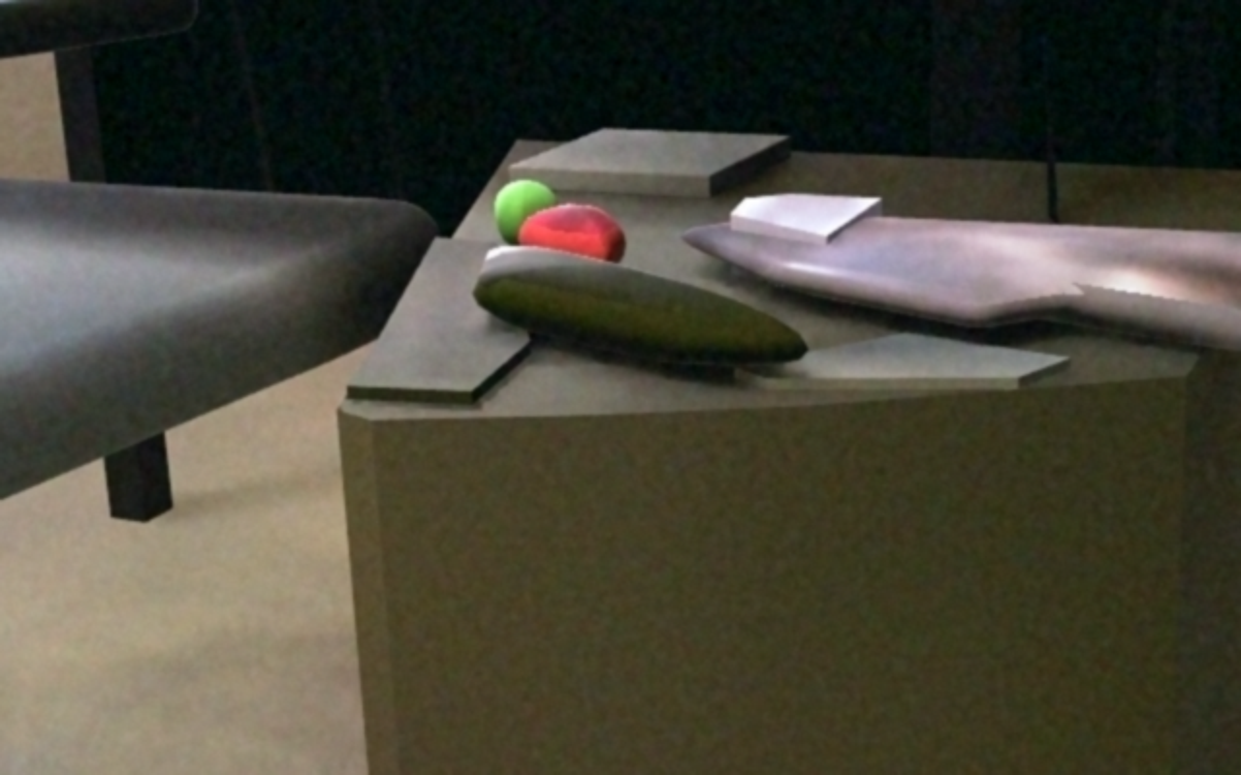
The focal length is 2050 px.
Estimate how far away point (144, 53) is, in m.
2.153
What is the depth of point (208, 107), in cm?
213.8
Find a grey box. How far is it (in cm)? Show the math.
Location: (708, 157)
Edges: (525, 158), (771, 168)
Apparent size = √((771 − 525)² + (168 − 158)²) = 246 px
Actual size ≈ 12.6 cm
Depth = focal length × actual size ÷ apparent size = 2050 × 12.6 ÷ 246 = 105.0 cm
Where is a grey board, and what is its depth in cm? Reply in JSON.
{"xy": [402, 365], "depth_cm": 71.7}
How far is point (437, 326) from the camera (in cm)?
76.5
